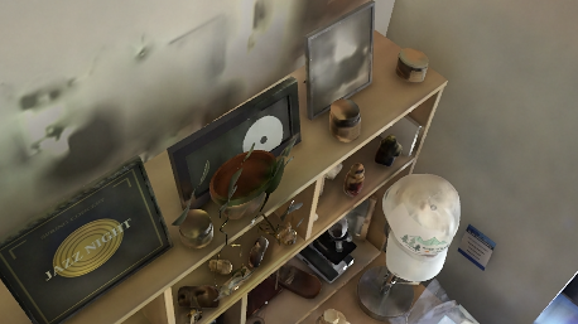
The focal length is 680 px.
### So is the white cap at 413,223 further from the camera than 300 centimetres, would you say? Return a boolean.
false

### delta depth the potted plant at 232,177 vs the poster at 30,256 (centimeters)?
21

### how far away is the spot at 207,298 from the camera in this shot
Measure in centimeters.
145

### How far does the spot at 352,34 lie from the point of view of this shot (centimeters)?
142

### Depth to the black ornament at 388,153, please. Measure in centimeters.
170

